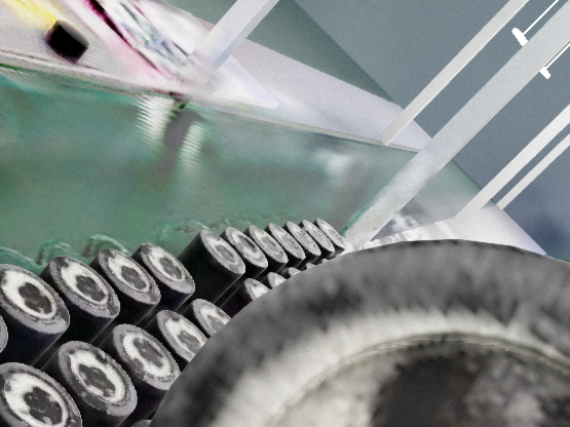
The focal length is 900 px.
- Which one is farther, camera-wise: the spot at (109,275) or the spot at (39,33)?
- The spot at (39,33).
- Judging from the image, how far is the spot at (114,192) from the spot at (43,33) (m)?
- Approx. 0.38 metres.
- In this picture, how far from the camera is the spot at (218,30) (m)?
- Approx. 1.61 metres.
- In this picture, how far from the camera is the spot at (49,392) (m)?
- Approx. 0.53 metres.
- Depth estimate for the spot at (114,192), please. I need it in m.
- Approx. 1.13 metres.
